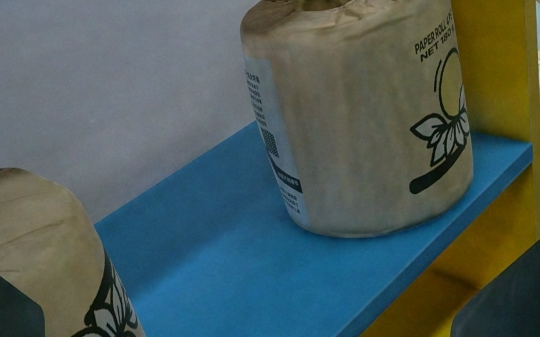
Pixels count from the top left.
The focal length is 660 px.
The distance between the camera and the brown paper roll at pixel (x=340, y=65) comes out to 291 mm.
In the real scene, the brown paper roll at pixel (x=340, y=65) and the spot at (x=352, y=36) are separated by 14 mm, point to point.
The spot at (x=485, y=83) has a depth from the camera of 387 mm.
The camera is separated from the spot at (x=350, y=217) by 339 mm.
